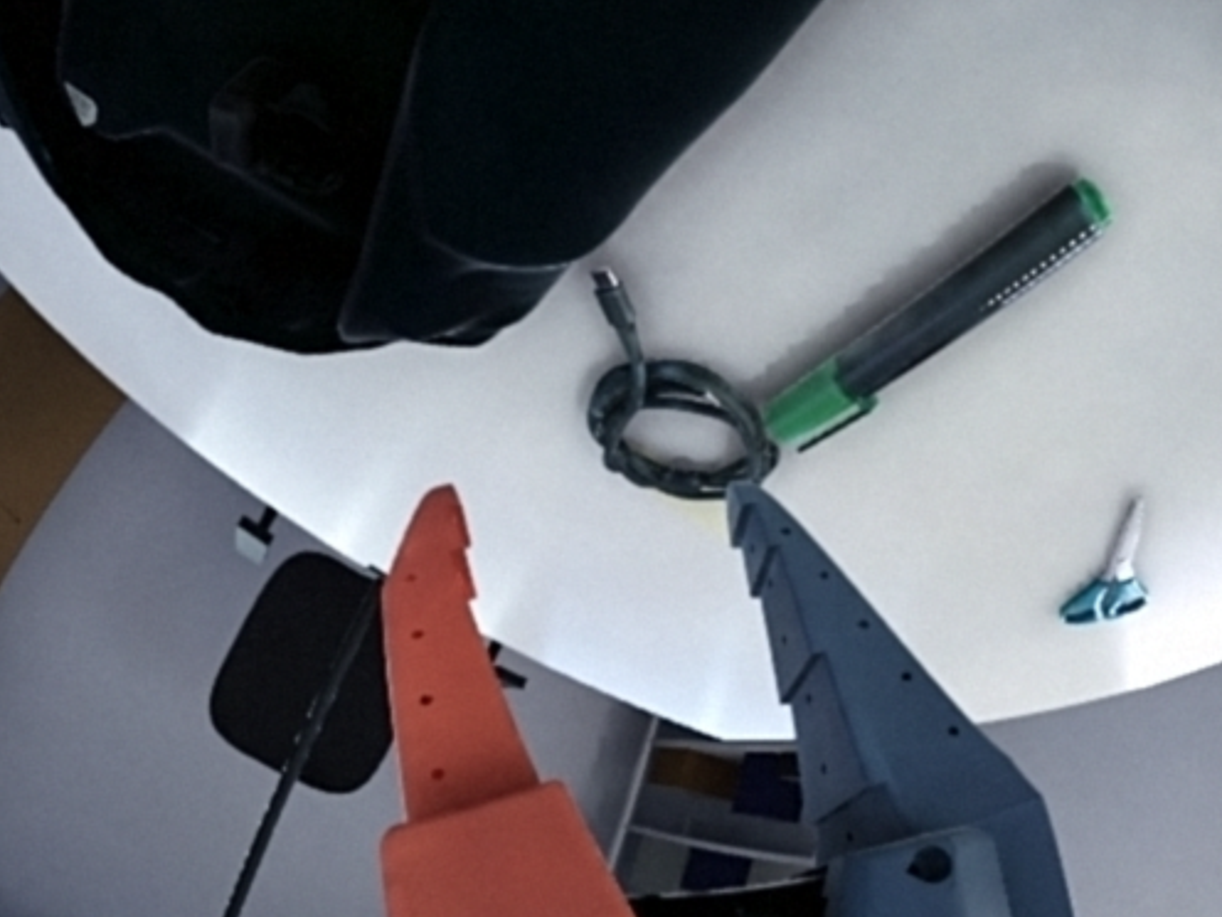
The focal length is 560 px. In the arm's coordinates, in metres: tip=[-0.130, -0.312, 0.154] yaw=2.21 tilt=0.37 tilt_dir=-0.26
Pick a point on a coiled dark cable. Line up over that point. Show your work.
Coiled dark cable: at (767, 457)
Spot straight below the gripper: (715, 242)
Gap right in the picture ~ 0.034 m
Gap up in the picture ~ -0.078 m
Picture right, in the arm's axes = (cos(yaw), sin(yaw)) = (cos(2.21), sin(2.21)) = (-0.597, 0.803)
Picture up, in the arm's axes = (-sin(yaw), cos(yaw)) = (-0.803, -0.597)
Move = gap right * picture right + gap up * picture up = 0.034 * (-0.597, 0.803) + (-0.078) * (-0.803, -0.597) = (0.042, 0.074) m
Goal = tip + move = (-0.130, -0.312) + (0.042, 0.074) = (-0.088, -0.238) m
Length of the move = sqrt(0.042**2 + 0.074**2) = 0.085 m
Lined up before moving (within 0.02 m)? 0.085 >= 0.02, so no
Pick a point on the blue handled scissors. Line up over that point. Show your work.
Blue handled scissors: at (1122, 563)
Spot straight below the gripper: (715, 242)
Gap right in the picture ~ 0.238 m
Gap up in the picture ~ -0.101 m
Picture right, in the arm's axes = (cos(yaw), sin(yaw)) = (cos(2.21), sin(2.21)) = (-0.597, 0.803)
Picture up, in the arm's axes = (-sin(yaw), cos(yaw)) = (-0.803, -0.597)
Move = gap right * picture right + gap up * picture up = 0.238 * (-0.597, 0.803) + (-0.101) * (-0.803, -0.597) = (-0.061, 0.251) m
Goal = tip + move = (-0.130, -0.312) + (-0.061, 0.251) = (-0.191, -0.061) m
Length of the move = sqrt((-0.061)**2 + 0.251**2) = 0.258 m
Lined up before moving (within 0.02 m)? 0.258 >= 0.02, so no
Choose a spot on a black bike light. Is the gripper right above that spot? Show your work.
Black bike light: at (269, 104)
Spot straight below the gripper: (715, 242)
Gap right in the picture ~ -0.123 m
Gap up in the picture ~ 0.047 m
Picture right, in the arm's axes = (cos(yaw), sin(yaw)) = (cos(2.21), sin(2.21)) = (-0.597, 0.803)
Picture up, in the arm's axes = (-sin(yaw), cos(yaw)) = (-0.803, -0.597)
Move = gap right * picture right + gap up * picture up = -0.123 * (-0.597, 0.803) + 0.047 * (-0.803, -0.597) = (0.036, -0.127) m
Goal = tip + move = (-0.130, -0.312) + (0.036, -0.127) = (-0.094, -0.439) m
Length of the move = sqrt(0.036**2 + (-0.127)**2) = 0.132 m
Lined up (within 0.02 m)? 0.132 >= 0.02, so no
